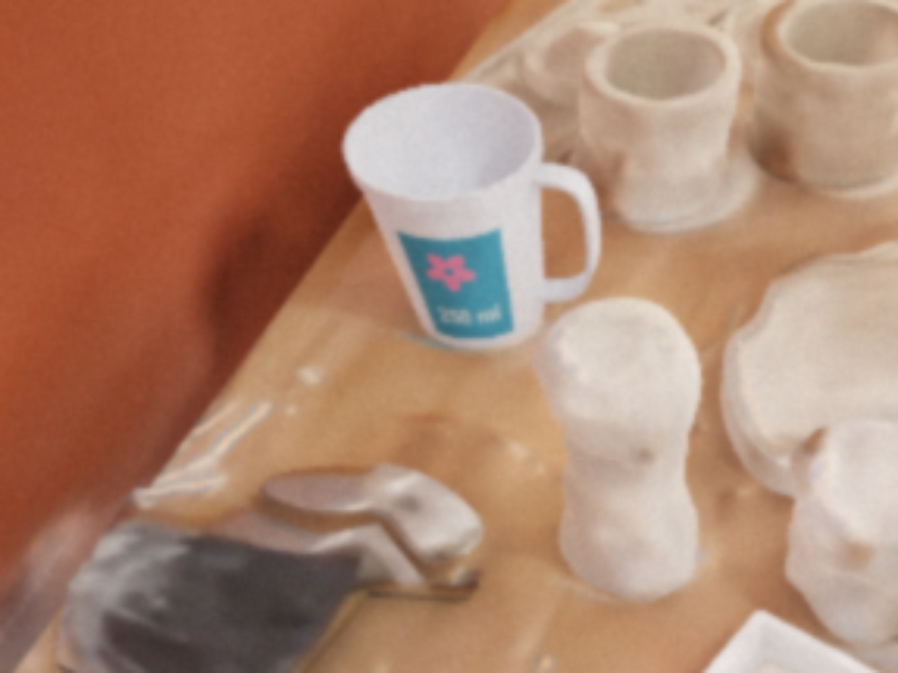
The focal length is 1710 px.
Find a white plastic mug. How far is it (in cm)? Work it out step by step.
Location: (477, 195)
Endpoints: (425, 84), (538, 320)
Span in pixels = √((538 − 425)² + (320 − 84)²) = 262 px
True span ≈ 11.7 cm
Distance from the camera = focal length × true span ÷ span in pixels = 1710 × 11.7 ÷ 262 = 76.4 cm
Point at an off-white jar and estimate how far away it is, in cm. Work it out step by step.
Location: (630, 107)
Endpoints: (643, 225), (664, 19)
Span in pixels = √((664 − 643)² + (225 − 19)²) = 207 px
True span ≈ 10.3 cm
Distance from the camera = focal length × true span ÷ span in pixels = 1710 × 10.3 ÷ 207 = 85.1 cm
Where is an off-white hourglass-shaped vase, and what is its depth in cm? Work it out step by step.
Location: (642, 518)
Endpoints: (606, 300), (652, 600)
Span in pixels = √((652 − 606)² + (600 − 300)²) = 304 px
True span ≈ 12.2 cm
Distance from the camera = focal length × true span ÷ span in pixels = 1710 × 12.2 ÷ 304 = 68.6 cm
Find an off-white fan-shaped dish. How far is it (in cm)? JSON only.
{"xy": [786, 361], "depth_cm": 74.6}
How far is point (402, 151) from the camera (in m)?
0.777
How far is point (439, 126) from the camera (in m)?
0.781
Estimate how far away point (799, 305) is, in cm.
77.3
